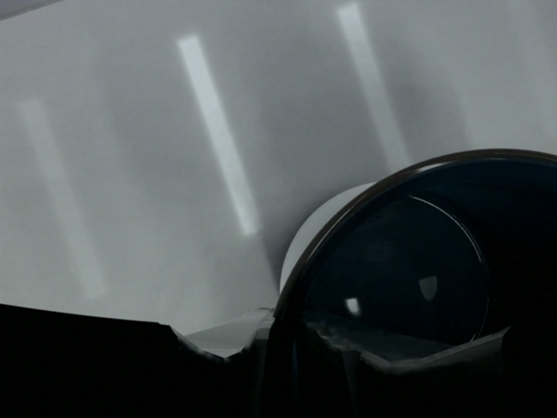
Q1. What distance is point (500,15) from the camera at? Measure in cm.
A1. 15.6

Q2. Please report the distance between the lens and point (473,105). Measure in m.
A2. 0.157

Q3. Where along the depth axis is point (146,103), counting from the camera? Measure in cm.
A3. 15.5

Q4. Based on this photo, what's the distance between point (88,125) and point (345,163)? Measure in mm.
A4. 103

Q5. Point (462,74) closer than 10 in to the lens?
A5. Yes.

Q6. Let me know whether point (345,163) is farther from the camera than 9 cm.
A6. Yes.

